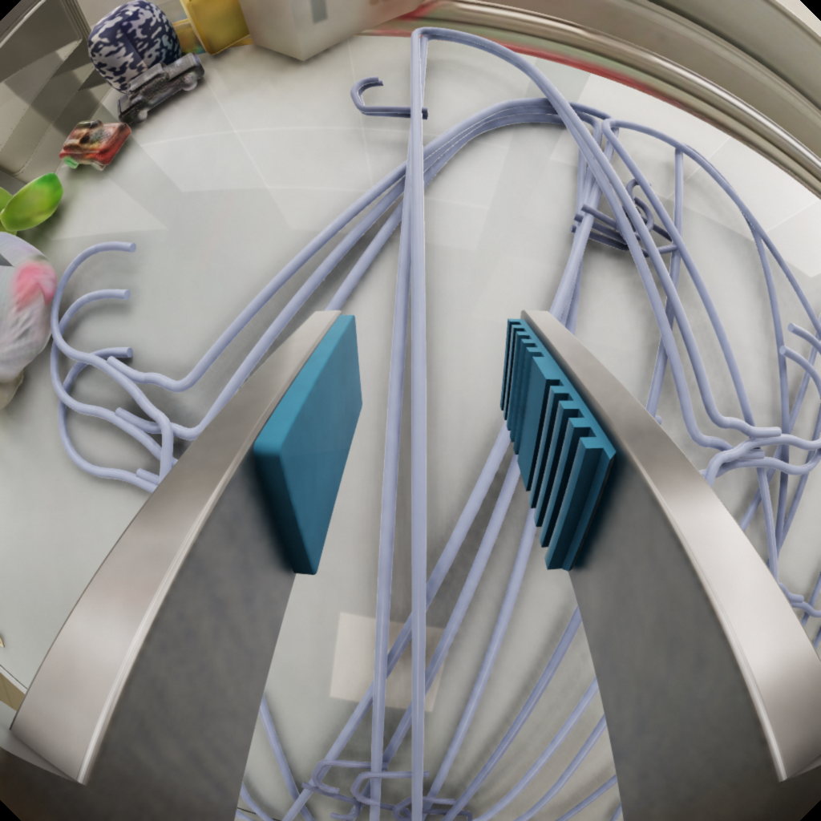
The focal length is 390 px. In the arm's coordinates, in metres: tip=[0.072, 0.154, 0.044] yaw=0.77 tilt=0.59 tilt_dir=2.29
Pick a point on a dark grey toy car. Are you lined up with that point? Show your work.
Dark grey toy car: pixel (159, 78)
Going straight down, the gripper lands at: (425, 387)
Error right in the image ≈ -0.160 m
Error up in the image ≈ 0.196 m
Image right, in the arm's axes = (cos(yaw), sin(yaw)) = (cos(0.77), sin(0.77)) = (0.718, 0.696)
Image up, in the arm's axes = (-sin(yaw), cos(yaw)) = (-0.696, 0.718)
Move = error right × image right + error up × image up = -0.160 × (0.718, 0.696) + 0.196 × (-0.696, 0.718) = (-0.251, 0.029) m
Goal = tip + move = (0.072, 0.154) + (-0.251, 0.029) = (-0.179, 0.183) m
Distance to move = √((-0.251)² + 0.029²) = 0.253 m
Lined up (within 0.02 m)? 0.253 ≥ 0.02, so no
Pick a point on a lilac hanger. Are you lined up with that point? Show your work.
Lilac hanger: pixel (418, 277)
Going straight down, the gripper lands at: (425, 387)
Error right in the image ≈ -0.003 m
Error up in the image ≈ 0.039 m
Image right, in the arm's axes = (cos(yaw), sin(yaw)) = (cos(0.77), sin(0.77)) = (0.718, 0.696)
Image up, in the arm's axes = (-sin(yaw), cos(yaw)) = (-0.696, 0.718)
Move = error right × image right + error up × image up = -0.003 × (0.718, 0.696) + 0.039 × (-0.696, 0.718) = (-0.029, 0.026) m
Goal = tip + move = (0.072, 0.154) + (-0.029, 0.026) = (0.043, 0.180) m
Distance to move = √((-0.029)² + 0.026²) = 0.039 m
Lined up (within 0.02 m)? 0.039 ≥ 0.02, so no
